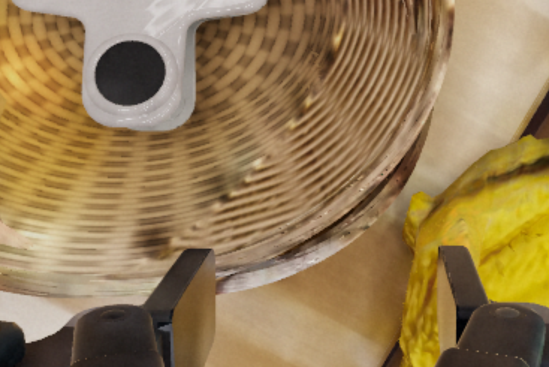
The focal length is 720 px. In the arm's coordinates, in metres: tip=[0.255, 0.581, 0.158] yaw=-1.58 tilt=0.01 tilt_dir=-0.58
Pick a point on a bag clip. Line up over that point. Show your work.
Bag clip: pixel (153, 62)
Spot straight below the gripper: (332, 211)
Offset right in the picture ≈ -0.058 m
Offset up in the picture ≈ 0.046 m
Picture right, in the arm's axes = (cos(yaw), sin(yaw)) = (cos(-1.58), sin(-1.58)) = (-0.009, -1.000)
Picture up, in the arm's axes = (-sin(yaw), cos(yaw)) = (1.000, -0.009)
Move = offset right × picture right + offset up × picture up = -0.058 × (-0.009, -1.000) + 0.046 × (1.000, -0.009) = (0.047, 0.058) m
Goal = tip + move = (0.255, 0.581) + (0.047, 0.058) = (0.302, 0.639) m
Distance to move = √(0.047² + 0.058²) = 0.075 m
Lined up before moving (within 0.02 m)? 0.075 ≥ 0.02, so no
